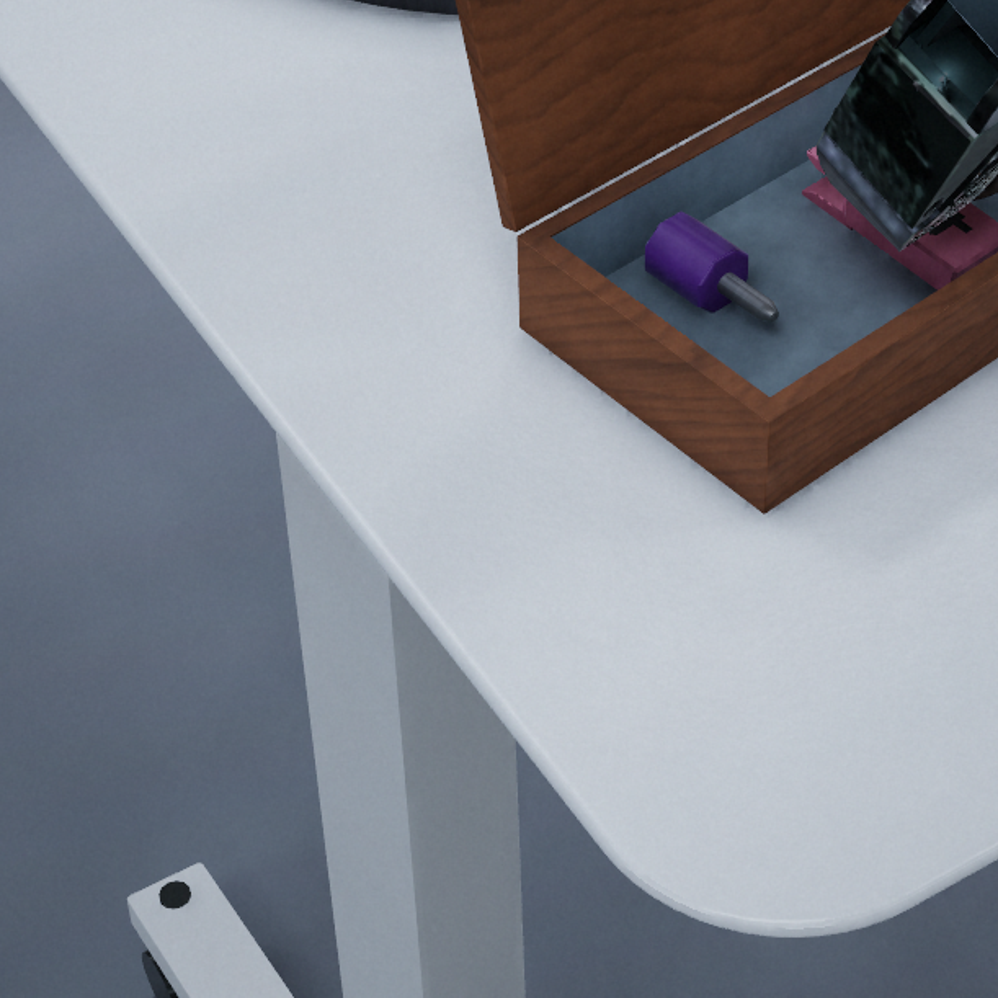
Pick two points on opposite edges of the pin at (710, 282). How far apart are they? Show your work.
Real size ≈ 1.5 cm
Edges: (695, 305), (735, 245)
Apparent size = √((735 − 695)² + (305 − 245)²) = 72 px
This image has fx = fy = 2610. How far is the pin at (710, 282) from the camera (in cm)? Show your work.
Distance = focal length × real size ÷ apparent size = 2610 × 1.5 ÷ 72 = 54.4 cm
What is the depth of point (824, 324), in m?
0.56
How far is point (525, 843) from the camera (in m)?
1.43
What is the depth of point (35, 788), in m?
1.45
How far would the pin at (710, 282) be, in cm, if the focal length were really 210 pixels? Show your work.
Distance = focal length × real size ÷ apparent size = 210 × 1.5 ÷ 72 = 4.4 cm
